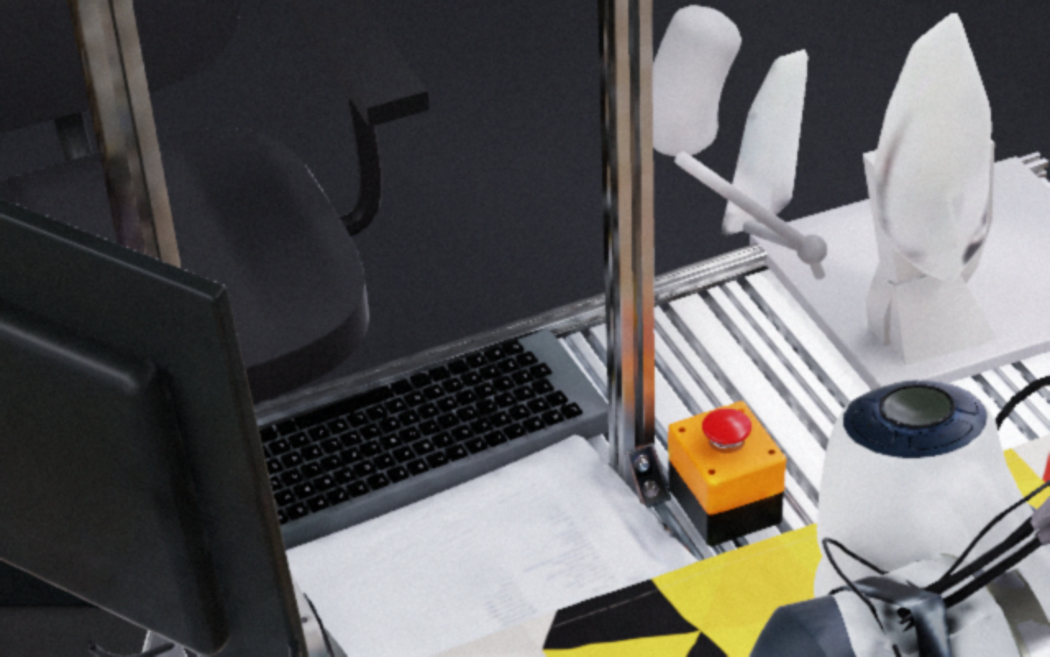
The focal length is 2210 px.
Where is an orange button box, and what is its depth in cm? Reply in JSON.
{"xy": [721, 487], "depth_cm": 175.4}
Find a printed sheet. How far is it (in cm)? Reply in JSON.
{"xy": [547, 508], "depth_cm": 182.7}
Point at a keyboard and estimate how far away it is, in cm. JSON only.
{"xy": [406, 419], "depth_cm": 189.2}
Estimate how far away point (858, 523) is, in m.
1.08
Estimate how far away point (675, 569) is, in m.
1.77
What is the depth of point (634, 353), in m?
1.78
